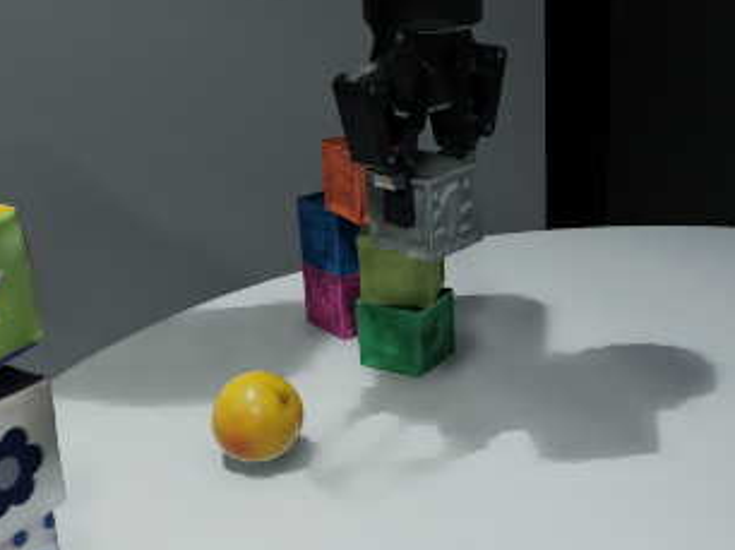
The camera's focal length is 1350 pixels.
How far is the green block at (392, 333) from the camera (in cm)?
105.2
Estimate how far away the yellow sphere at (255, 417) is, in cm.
87.1
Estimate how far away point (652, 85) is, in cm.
207.9
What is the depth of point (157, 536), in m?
0.818
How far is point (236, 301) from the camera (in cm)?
116.0
